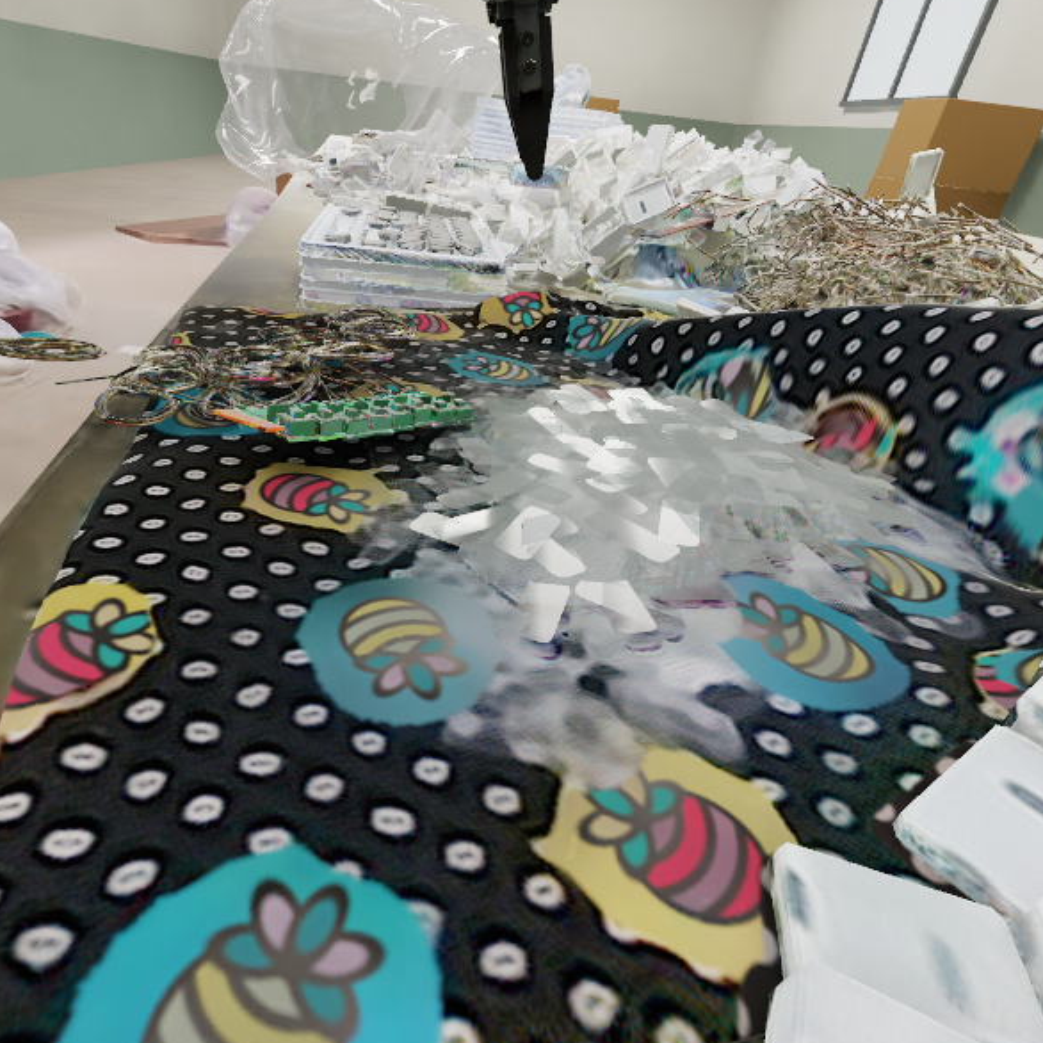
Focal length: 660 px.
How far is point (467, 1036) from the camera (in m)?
0.07
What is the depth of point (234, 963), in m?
0.07
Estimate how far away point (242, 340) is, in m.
0.23
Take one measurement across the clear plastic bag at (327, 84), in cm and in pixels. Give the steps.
Real size ≈ 21.5 cm
Edge pixels: (226, 44), (460, 138)
Size in pixels = √((460 - 226)² + (138 - 44)²) = 252 px
